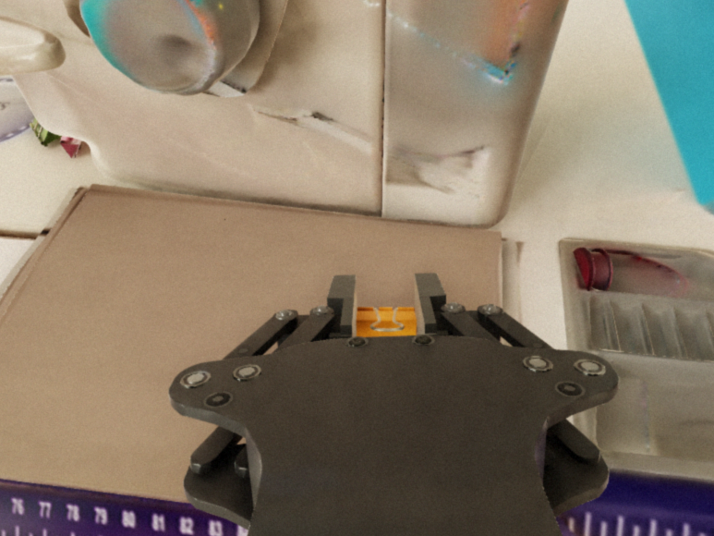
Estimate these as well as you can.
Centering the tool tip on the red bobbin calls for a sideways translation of 3.4 inches to the right.
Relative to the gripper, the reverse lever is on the left.
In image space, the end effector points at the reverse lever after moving up.
